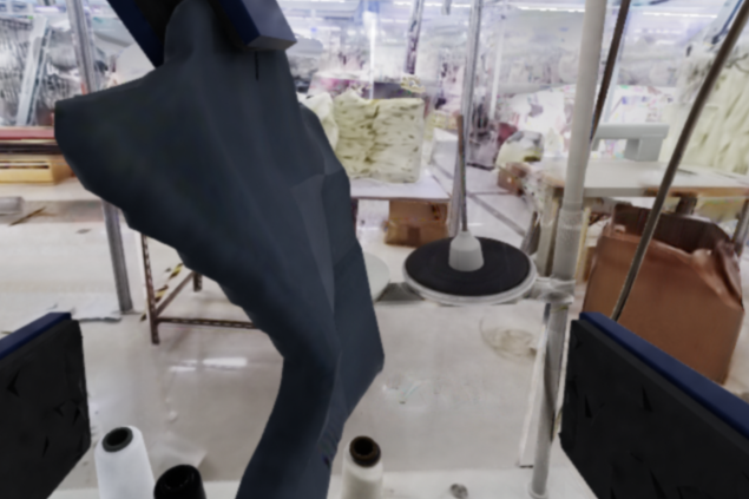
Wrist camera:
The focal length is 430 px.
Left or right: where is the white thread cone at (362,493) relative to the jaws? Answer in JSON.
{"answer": "right"}
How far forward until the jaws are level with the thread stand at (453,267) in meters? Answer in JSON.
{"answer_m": 0.32}
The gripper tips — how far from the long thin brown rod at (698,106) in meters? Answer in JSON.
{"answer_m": 0.32}
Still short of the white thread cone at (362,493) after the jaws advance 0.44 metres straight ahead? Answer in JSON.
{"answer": false}
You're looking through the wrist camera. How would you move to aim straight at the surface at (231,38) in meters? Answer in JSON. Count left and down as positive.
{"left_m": 0.02, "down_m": -0.06}
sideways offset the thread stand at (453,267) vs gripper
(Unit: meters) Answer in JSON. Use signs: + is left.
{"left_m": -0.11}
